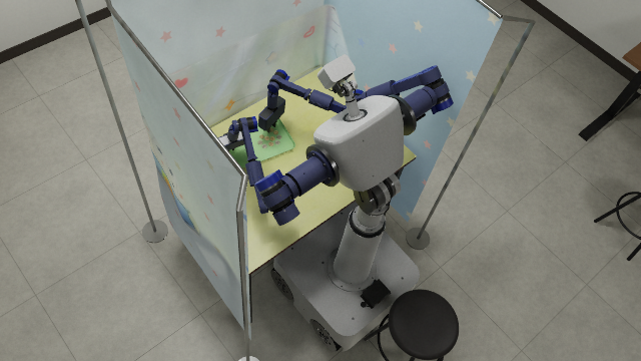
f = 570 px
Q: Compute the depth of the stool at (411,316) in camera coordinates. (Unit: m) Answer in JSON.
A: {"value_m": 2.57}
Q: Compute the depth of the spot at pixel (442,269) in camera coordinates. (Unit: m) Answer in JSON.
A: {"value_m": 3.22}
Q: Compute the depth of the spot at pixel (542,163) in camera coordinates. (Unit: m) Answer in JSON.
A: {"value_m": 3.68}
Q: Compute the depth of the spot at pixel (321,353) in camera coordinates. (Unit: m) Answer in JSON.
A: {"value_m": 2.91}
